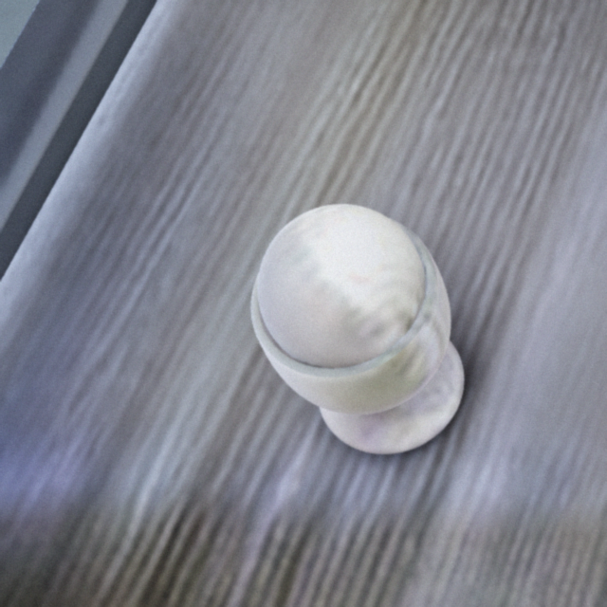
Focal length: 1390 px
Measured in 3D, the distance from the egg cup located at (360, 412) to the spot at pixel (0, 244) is 15.6cm.
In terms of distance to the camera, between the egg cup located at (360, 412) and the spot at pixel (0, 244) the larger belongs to the spot at pixel (0, 244).
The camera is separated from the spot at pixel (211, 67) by 47.3cm.
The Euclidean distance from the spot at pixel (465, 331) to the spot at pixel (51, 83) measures 17.3cm.
